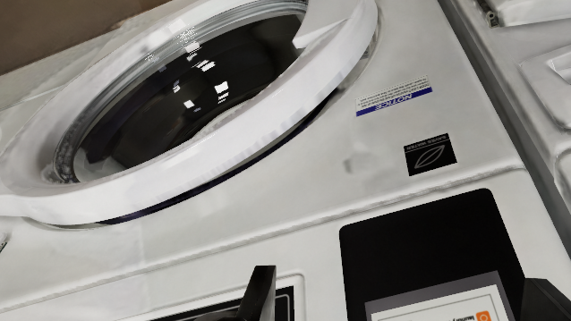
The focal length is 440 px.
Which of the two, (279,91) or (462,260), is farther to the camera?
(279,91)

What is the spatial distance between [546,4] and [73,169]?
0.581 meters

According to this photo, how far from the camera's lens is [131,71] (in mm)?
769

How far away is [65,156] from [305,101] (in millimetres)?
378

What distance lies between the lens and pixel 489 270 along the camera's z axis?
0.254 m

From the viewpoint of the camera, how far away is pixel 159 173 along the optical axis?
42.4 cm

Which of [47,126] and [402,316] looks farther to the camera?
[47,126]

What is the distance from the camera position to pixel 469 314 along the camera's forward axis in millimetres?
246

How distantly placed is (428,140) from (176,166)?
0.748ft

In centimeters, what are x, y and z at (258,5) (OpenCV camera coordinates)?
(-4.4, -25.7, 72.4)

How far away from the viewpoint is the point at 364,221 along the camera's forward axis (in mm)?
312

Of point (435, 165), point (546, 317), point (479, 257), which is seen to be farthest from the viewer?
point (435, 165)

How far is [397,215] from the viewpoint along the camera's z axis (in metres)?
0.303

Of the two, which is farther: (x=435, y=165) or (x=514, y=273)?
(x=435, y=165)

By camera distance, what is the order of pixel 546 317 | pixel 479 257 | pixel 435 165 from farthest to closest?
pixel 435 165
pixel 479 257
pixel 546 317

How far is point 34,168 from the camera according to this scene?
0.567 meters

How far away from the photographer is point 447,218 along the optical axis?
0.284 metres

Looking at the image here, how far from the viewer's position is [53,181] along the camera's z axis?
513 millimetres

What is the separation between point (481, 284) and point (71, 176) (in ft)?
1.675

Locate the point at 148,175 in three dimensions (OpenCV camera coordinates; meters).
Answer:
(-0.125, 0.013, 0.425)

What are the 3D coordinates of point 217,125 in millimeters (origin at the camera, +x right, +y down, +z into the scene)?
(-63, -33, 423)

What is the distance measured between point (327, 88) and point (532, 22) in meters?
0.203

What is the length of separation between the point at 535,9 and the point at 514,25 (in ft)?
0.075
